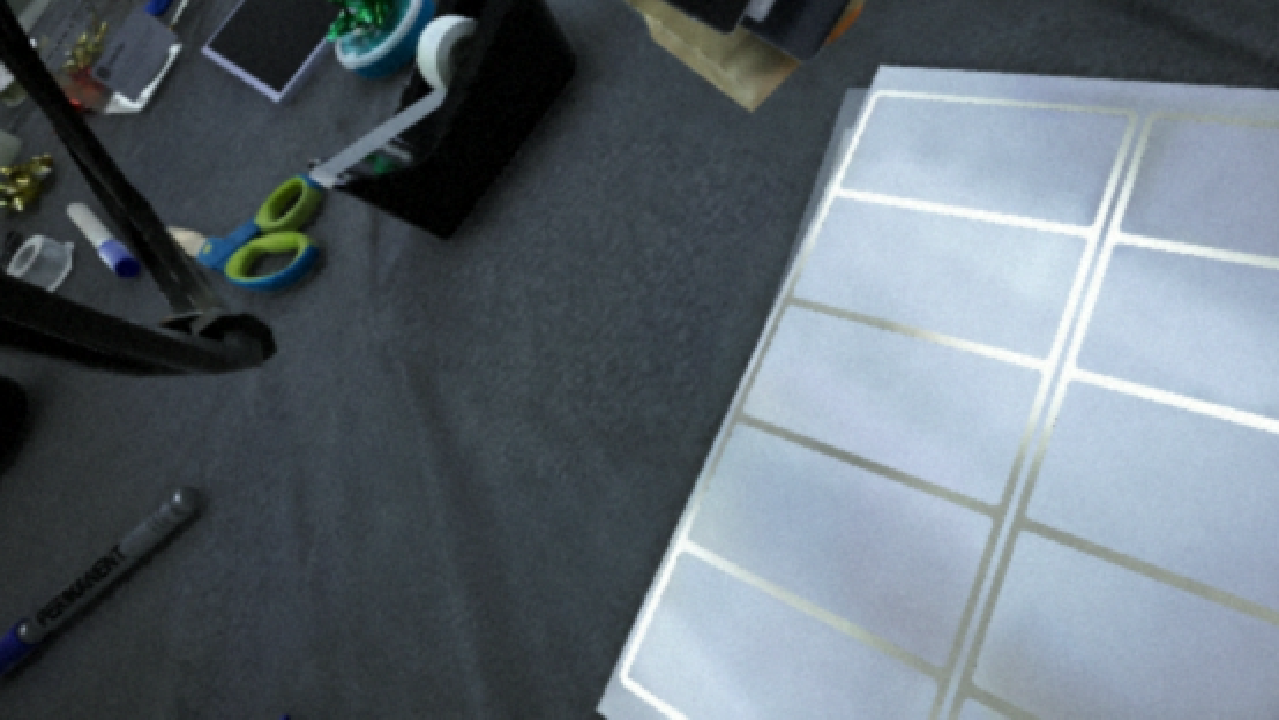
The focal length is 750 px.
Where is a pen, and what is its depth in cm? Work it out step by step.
Location: (146, 536)
Opposite edges: (20, 641), (198, 490)
Span in pixels = √((198 - 20)² + (641 - 490)²) = 233 px
Real span ≈ 13.0 cm
Depth = focal length · real span / span in pixels = 750 · 13.0 / 233 = 41.8 cm
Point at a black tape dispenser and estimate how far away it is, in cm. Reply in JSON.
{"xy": [428, 174], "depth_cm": 38.6}
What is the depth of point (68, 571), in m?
0.445
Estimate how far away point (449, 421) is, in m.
0.360
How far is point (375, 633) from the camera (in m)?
0.326
